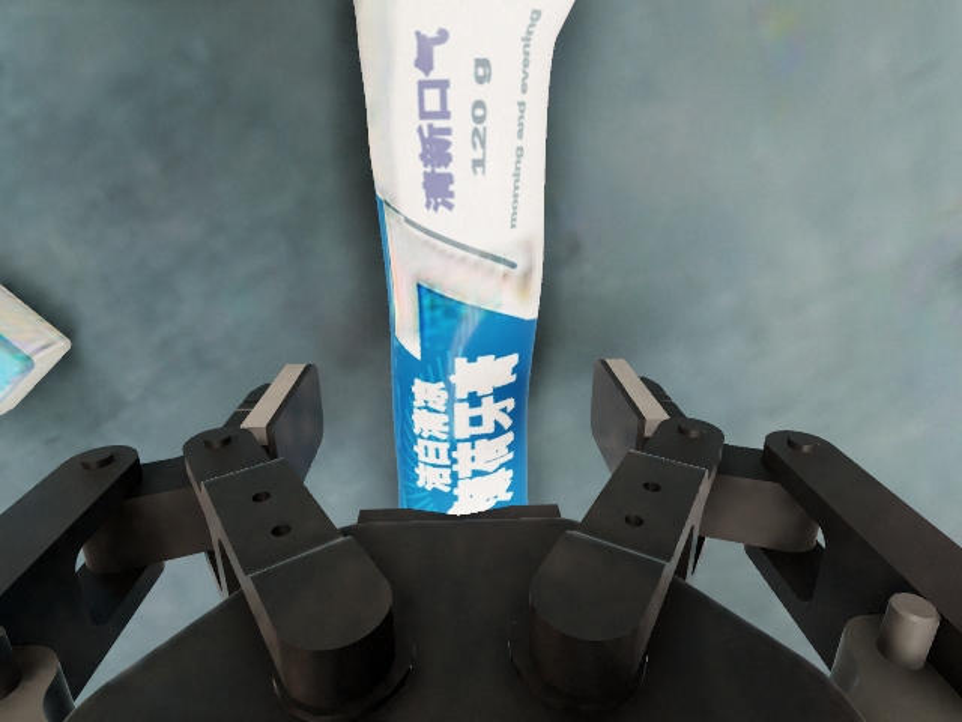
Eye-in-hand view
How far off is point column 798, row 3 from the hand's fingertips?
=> roughly 13 cm
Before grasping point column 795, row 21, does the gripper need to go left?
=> nope
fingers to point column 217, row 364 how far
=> roughly 8 cm
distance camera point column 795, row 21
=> roughly 15 cm
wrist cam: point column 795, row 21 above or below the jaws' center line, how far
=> up: 9 cm
